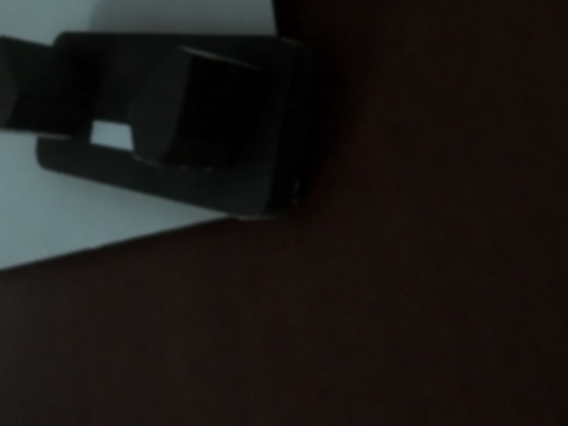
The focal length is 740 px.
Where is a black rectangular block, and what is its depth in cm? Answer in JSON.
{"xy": [220, 132], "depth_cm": 23.0}
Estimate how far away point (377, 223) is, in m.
0.232
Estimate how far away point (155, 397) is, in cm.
29.2
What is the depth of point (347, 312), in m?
0.236
